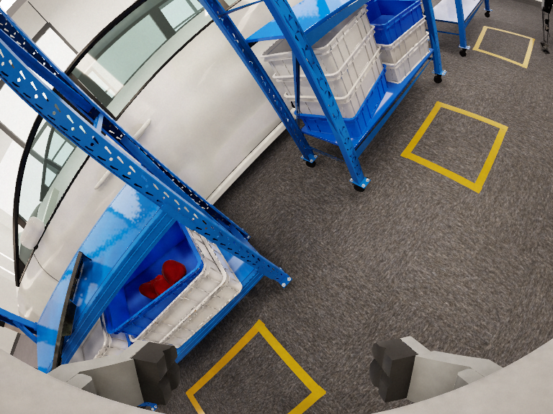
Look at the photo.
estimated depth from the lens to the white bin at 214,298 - 992 millimeters
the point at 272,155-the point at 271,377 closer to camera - The point at 271,377
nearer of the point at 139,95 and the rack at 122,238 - The rack at 122,238
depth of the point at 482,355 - 668 millimeters
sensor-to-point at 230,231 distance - 1375 millimeters
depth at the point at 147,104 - 1263 millimeters
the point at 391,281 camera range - 1035 millimeters
